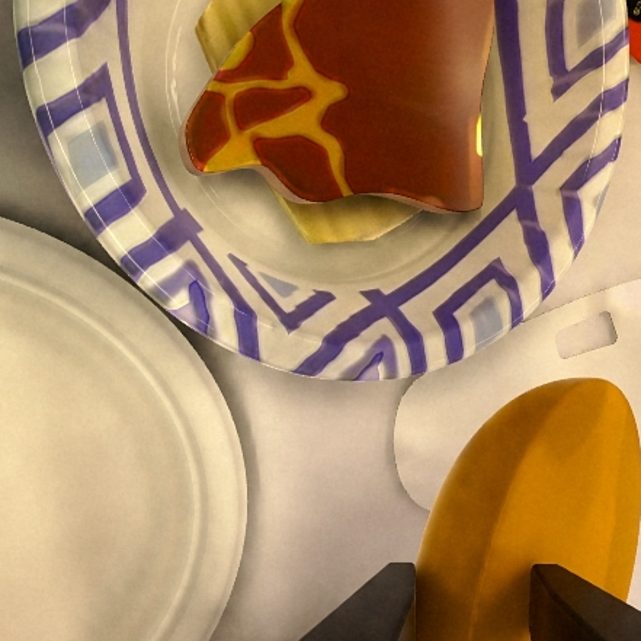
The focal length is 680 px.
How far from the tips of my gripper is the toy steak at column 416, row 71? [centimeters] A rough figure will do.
Distance is 14 centimeters.
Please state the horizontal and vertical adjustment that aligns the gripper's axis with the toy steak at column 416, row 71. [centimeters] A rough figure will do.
Shift 1 centimeter left and 10 centimeters up.
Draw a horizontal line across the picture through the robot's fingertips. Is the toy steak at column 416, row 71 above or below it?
The toy steak at column 416, row 71 appears above the robot's fingertips in the picture.
